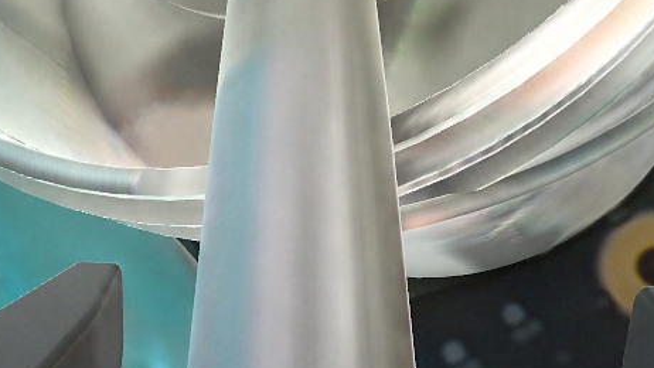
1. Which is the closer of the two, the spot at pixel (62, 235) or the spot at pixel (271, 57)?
the spot at pixel (271, 57)
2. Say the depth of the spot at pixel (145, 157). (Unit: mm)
366 mm
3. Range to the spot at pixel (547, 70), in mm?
225 mm
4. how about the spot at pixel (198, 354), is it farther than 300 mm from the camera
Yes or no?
no
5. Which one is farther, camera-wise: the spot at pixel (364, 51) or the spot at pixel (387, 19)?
the spot at pixel (387, 19)
